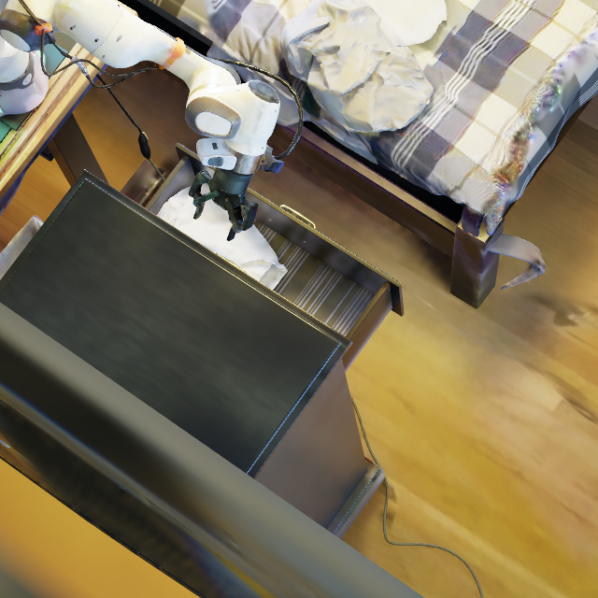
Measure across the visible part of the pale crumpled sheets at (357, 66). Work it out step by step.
True span ≈ 31.5 cm
Edges: (286, 66), (420, 66)
Span in the image = 420 - 286 = 134 px
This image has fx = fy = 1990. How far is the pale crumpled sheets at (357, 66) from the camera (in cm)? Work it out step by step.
Distance = focal length × true span / span in the image = 1990 × 31.5 / 134 = 467.8 cm
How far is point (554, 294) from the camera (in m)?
5.14
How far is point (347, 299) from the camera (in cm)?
440.3
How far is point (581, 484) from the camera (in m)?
4.98
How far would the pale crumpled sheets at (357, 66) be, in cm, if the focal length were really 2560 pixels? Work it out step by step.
Distance = focal length × true span / span in the image = 2560 × 31.5 / 134 = 601.8 cm
